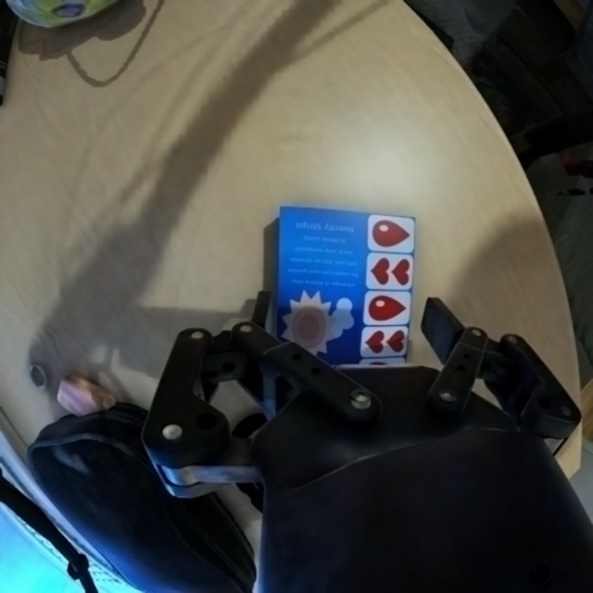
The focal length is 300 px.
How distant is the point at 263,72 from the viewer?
0.165 m

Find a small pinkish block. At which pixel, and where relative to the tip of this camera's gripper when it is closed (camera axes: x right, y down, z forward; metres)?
[78,399], offset (-0.198, 0.078, 0.006)

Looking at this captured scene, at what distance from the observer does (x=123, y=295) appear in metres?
0.186

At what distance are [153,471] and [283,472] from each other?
154 millimetres

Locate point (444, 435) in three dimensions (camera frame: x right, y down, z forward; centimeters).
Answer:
(4.0, 3.8, 7.0)

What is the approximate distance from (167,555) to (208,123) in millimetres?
320

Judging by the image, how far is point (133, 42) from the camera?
15.4cm

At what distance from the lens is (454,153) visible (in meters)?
0.176

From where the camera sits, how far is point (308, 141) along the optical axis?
0.174 m

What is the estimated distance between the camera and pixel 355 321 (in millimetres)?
158

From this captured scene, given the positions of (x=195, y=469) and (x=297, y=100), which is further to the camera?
(x=297, y=100)

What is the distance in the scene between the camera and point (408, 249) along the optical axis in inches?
6.01

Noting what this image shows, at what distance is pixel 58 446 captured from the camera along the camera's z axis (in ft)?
0.503

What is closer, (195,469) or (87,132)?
(195,469)

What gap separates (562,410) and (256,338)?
0.114m

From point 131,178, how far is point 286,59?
0.443 ft

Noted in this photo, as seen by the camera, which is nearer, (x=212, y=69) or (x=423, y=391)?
(x=423, y=391)

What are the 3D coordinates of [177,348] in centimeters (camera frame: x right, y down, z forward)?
(-4.2, 1.9, 10.1)
